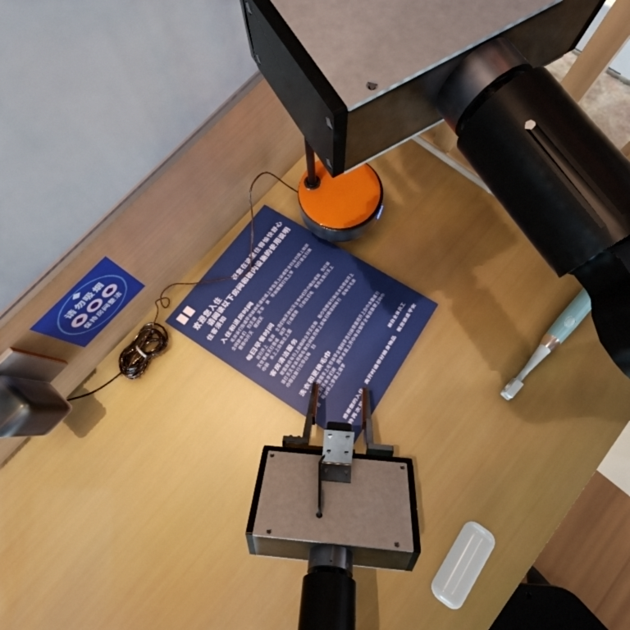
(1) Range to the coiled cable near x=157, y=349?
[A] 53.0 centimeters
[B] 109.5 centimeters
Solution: A
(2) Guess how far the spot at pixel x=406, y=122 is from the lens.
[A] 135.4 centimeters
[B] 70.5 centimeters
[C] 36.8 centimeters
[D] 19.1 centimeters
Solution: D
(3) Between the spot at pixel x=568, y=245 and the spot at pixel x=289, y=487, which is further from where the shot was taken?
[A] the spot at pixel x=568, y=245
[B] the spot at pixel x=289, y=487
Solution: B
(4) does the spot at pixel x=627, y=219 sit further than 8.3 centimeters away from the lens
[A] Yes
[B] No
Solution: A
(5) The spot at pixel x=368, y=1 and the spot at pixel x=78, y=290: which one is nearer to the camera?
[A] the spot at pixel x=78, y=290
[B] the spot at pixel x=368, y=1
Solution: B
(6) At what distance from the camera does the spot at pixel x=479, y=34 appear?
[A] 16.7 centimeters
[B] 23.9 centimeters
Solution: A
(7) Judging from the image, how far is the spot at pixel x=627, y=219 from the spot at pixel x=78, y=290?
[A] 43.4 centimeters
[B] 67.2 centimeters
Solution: A
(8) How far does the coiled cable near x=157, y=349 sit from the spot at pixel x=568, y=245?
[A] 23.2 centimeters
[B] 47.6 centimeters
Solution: B
